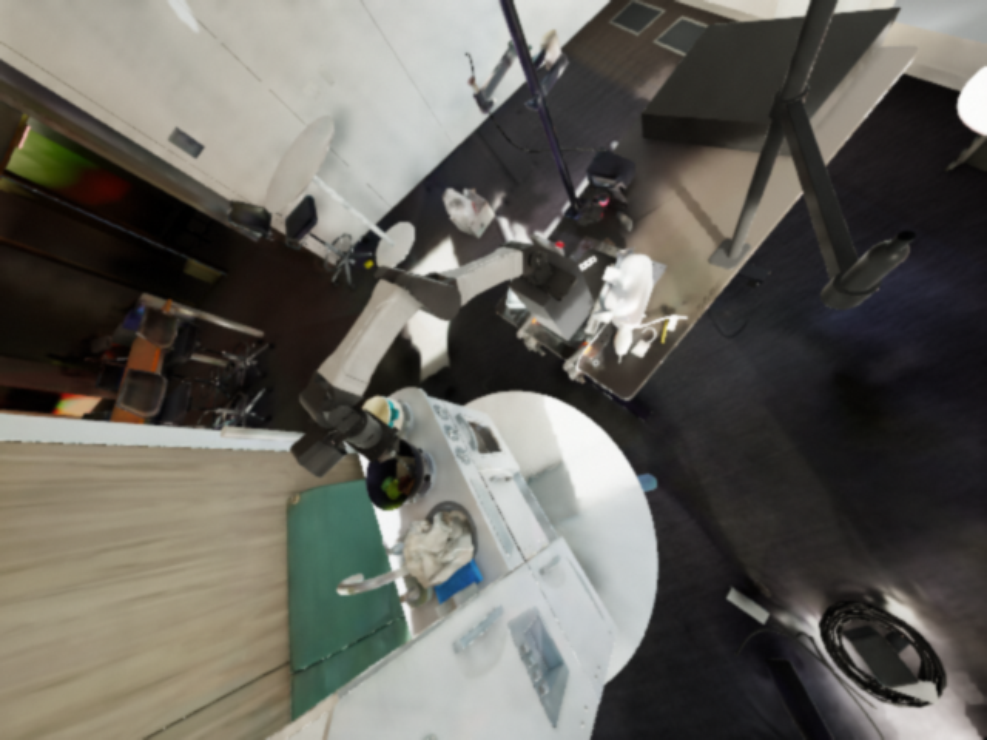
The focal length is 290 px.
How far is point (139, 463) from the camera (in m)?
1.25
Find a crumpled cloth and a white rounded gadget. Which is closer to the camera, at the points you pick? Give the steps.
Crumpled cloth: pixel (454, 532), depth: about 68.5 cm
White rounded gadget: pixel (629, 276), depth: about 78.3 cm
Depths: 68.5 < 78.3
Answer: crumpled cloth
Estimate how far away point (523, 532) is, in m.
0.76
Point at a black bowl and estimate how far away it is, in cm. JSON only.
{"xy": [386, 469], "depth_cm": 78.3}
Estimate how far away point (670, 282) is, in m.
0.86
